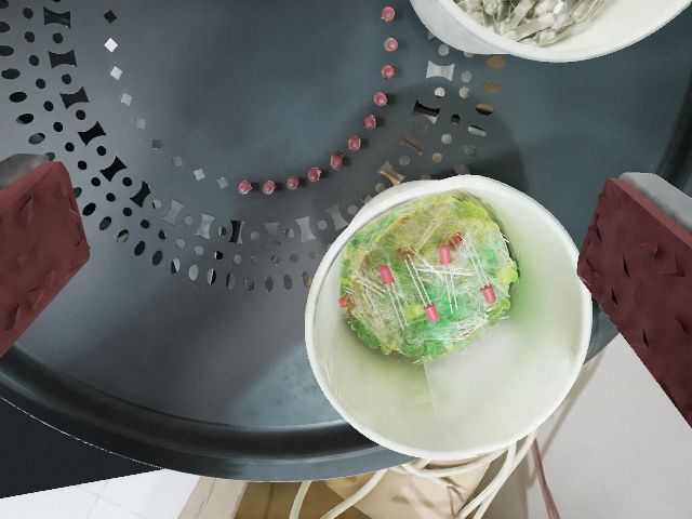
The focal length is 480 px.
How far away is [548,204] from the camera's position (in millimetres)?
252

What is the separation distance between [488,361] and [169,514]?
4.457 ft

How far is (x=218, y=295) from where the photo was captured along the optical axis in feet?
0.88

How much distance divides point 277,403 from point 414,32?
0.709ft

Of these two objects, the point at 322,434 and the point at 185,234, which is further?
the point at 322,434

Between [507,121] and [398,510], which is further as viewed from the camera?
[398,510]

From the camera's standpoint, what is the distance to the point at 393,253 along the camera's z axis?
0.745ft

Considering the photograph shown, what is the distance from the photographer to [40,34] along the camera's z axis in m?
0.23

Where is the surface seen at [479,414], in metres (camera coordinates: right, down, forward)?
(0.057, 0.067, 0.207)

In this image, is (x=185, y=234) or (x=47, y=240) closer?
(x=47, y=240)

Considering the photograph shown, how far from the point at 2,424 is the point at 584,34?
149.5 cm

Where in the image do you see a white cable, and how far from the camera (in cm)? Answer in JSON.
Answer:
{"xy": [410, 469], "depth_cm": 45.4}

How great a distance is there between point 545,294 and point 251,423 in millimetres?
187

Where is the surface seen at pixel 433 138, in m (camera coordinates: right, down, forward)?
(0.044, -0.061, 0.243)

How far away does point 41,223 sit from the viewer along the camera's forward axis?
65 millimetres

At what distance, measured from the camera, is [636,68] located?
233 millimetres

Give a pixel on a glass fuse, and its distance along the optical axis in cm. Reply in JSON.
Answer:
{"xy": [546, 18], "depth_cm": 18.8}

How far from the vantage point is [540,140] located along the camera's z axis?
0.797 ft

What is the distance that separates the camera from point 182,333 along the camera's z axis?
0.904ft
